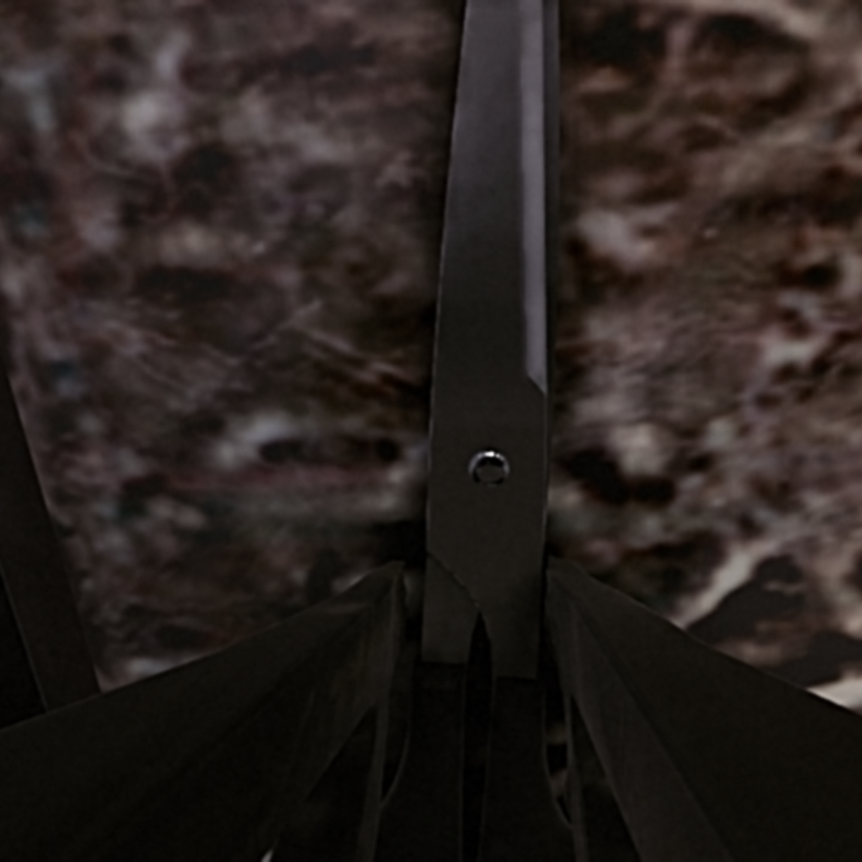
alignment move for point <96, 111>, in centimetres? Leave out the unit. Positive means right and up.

-3.5, 5.3

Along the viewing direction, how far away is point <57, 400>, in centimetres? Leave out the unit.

9.3

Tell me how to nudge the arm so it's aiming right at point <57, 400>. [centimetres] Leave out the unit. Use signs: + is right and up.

-4.4, 2.5

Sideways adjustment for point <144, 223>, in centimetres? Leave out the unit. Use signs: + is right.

-3.2

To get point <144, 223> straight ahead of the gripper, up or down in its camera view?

up

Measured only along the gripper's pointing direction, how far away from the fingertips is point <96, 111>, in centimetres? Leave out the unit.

0.5

